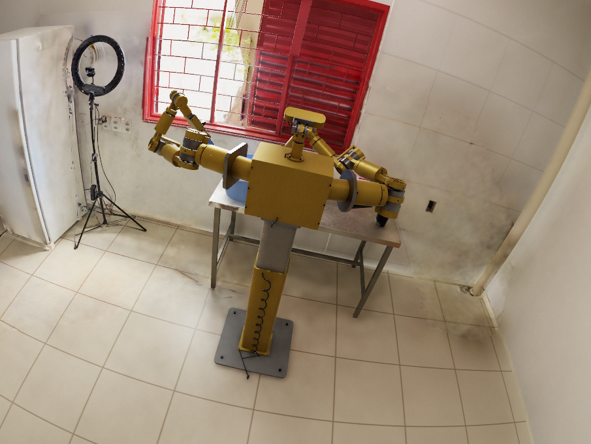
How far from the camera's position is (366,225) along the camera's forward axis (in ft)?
6.563

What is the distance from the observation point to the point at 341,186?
131.7cm

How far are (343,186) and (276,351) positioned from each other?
1206 mm

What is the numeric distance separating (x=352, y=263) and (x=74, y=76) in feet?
7.984

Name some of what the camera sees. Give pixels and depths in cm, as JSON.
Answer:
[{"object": "black tripod ring light", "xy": [112, 85], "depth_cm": 187.8}]

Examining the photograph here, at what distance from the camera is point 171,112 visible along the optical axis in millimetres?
1504

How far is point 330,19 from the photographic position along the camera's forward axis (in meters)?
1.891

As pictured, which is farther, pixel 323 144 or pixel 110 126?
pixel 110 126

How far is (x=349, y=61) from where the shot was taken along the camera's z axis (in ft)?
6.673

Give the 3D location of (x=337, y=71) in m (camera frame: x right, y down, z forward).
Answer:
(0.274, -0.991, 2.077)

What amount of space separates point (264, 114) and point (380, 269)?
4.346 feet

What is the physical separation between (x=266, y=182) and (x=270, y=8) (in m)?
1.382

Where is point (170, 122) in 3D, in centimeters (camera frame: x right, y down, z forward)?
(-61.3, -48.4, 153.1)

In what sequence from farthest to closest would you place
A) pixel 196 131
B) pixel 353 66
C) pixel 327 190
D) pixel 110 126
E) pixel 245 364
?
pixel 110 126 → pixel 353 66 → pixel 245 364 → pixel 196 131 → pixel 327 190

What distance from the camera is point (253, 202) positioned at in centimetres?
132.7

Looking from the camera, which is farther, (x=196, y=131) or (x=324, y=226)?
(x=324, y=226)

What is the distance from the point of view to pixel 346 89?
2138 millimetres

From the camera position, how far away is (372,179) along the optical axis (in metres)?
1.477
